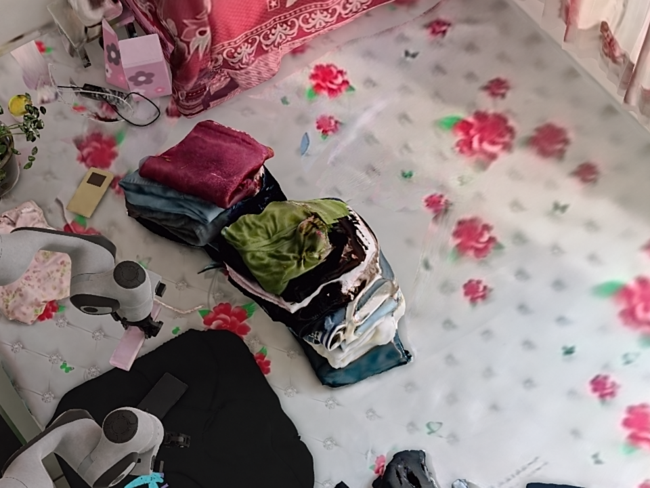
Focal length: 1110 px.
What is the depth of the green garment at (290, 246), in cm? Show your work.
Physical size ≈ 31.0 cm
Endpoints: (245, 275), (348, 210)
Apparent size = √((348 - 245)² + (275 - 210)²) = 122 px
Distance from the camera = focal length × physical size / apparent size = 1110 × 31.0 / 122 = 282.0 cm
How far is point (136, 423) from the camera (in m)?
2.237
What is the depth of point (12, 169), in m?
3.129
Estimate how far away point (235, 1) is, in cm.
312.3
